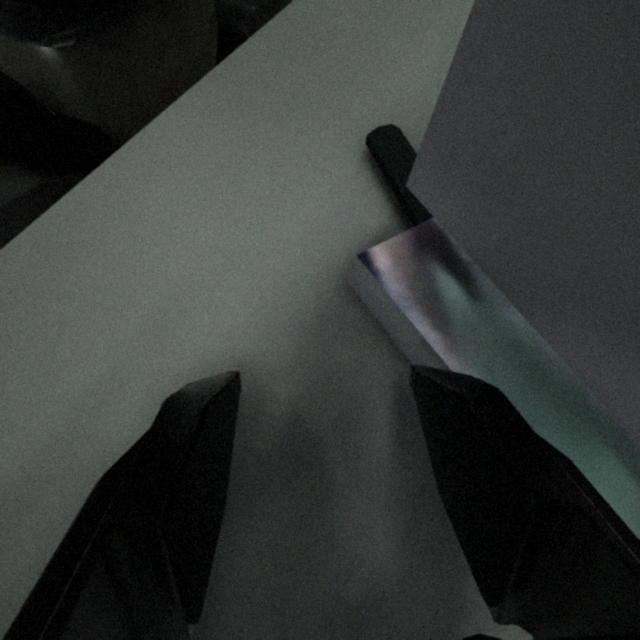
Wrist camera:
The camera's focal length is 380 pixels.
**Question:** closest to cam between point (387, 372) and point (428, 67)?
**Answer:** Point (387, 372).

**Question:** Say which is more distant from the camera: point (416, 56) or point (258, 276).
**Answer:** Point (416, 56).

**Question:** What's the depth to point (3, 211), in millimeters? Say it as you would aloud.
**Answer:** One hundred seventy-seven millimetres.

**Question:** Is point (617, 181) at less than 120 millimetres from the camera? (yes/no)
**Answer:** Yes.

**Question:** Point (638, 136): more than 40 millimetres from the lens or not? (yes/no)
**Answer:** Yes.

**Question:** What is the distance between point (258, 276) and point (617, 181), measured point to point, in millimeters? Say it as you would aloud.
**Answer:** Ninety-six millimetres.

